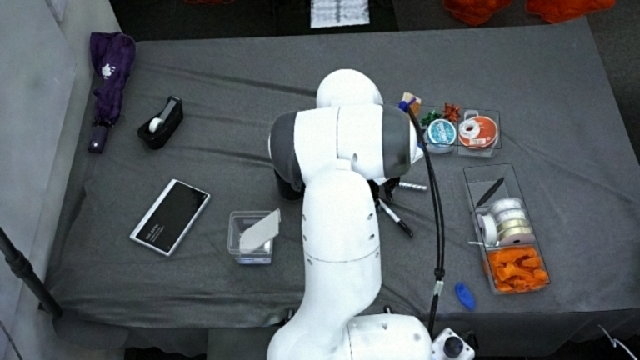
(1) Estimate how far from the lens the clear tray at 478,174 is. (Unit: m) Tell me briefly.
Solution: I'd estimate 1.53 meters.
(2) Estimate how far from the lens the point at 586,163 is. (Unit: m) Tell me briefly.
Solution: I'd estimate 1.57 meters.
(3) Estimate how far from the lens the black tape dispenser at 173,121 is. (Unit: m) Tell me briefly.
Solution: I'd estimate 1.64 meters.
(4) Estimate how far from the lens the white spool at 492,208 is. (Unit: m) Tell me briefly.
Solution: I'd estimate 1.44 meters.
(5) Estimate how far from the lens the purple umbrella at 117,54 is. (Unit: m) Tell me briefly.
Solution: I'd estimate 1.73 meters.
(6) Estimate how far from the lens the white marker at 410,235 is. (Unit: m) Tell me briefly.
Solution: I'd estimate 1.46 meters.
